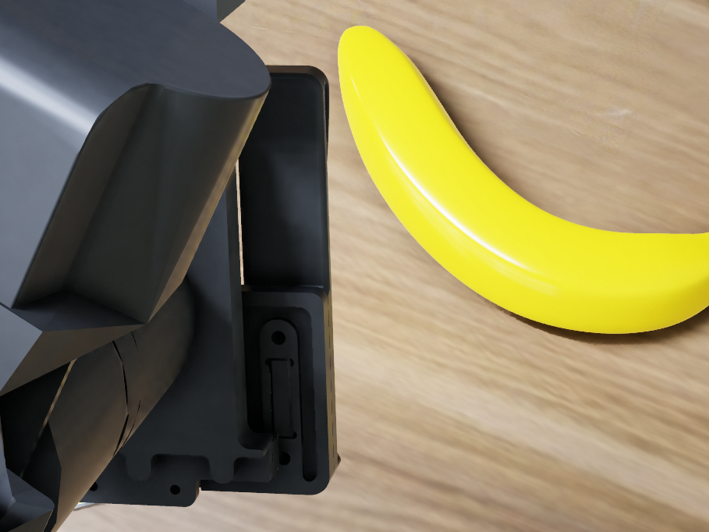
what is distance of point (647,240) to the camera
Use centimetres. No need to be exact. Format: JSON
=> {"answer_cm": 90}
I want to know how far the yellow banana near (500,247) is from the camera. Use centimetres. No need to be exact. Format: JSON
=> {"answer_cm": 89}
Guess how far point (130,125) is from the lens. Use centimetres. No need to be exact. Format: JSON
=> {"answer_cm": 48}
